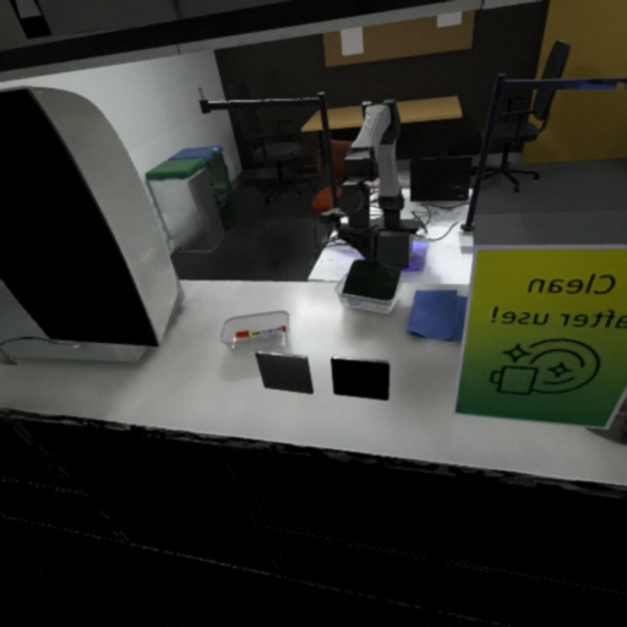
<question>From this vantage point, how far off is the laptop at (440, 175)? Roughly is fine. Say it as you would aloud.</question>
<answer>One hundred eighty-four centimetres.</answer>
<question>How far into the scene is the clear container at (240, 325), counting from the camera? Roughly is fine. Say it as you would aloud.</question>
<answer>One hundred five centimetres.</answer>
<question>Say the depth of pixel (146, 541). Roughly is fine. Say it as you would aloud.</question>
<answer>One hundred thirty-seven centimetres.</answer>
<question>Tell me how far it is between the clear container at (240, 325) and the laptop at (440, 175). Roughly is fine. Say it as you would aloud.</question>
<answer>One hundred thirty centimetres.</answer>
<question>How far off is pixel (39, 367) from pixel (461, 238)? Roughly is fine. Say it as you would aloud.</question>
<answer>One hundred fifty-three centimetres.</answer>
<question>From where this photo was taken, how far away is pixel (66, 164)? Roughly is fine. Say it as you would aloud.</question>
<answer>Forty-nine centimetres.</answer>
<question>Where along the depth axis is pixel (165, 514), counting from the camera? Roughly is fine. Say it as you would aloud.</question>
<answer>One hundred sixteen centimetres.</answer>
